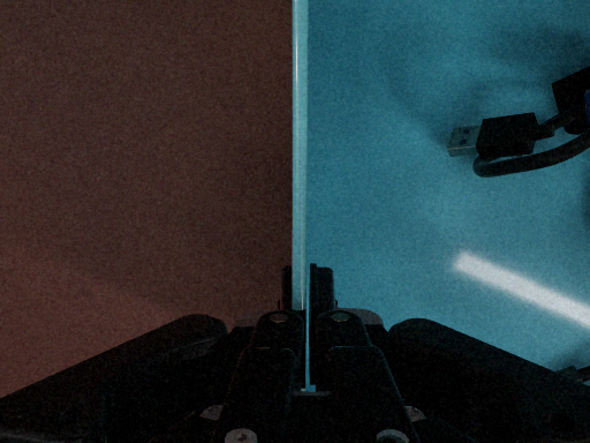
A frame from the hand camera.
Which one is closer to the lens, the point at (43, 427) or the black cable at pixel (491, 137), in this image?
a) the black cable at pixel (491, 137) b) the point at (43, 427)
b) the point at (43, 427)

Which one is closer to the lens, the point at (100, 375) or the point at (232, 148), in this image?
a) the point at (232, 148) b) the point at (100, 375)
b) the point at (100, 375)

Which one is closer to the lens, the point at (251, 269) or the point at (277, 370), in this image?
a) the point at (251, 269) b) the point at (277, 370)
b) the point at (277, 370)

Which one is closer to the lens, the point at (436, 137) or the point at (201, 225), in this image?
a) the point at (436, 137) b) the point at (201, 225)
a) the point at (436, 137)

